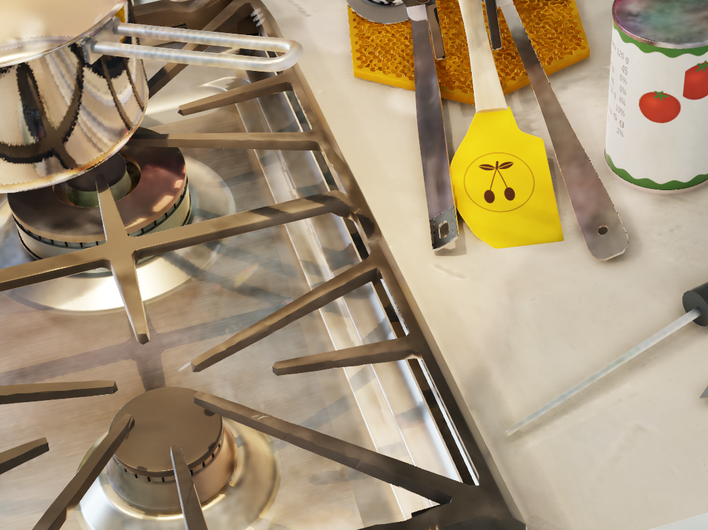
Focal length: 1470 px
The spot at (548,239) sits 90.0cm from the camera.
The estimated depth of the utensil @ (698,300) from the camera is 82.6cm.
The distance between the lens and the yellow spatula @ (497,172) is 93.1cm.
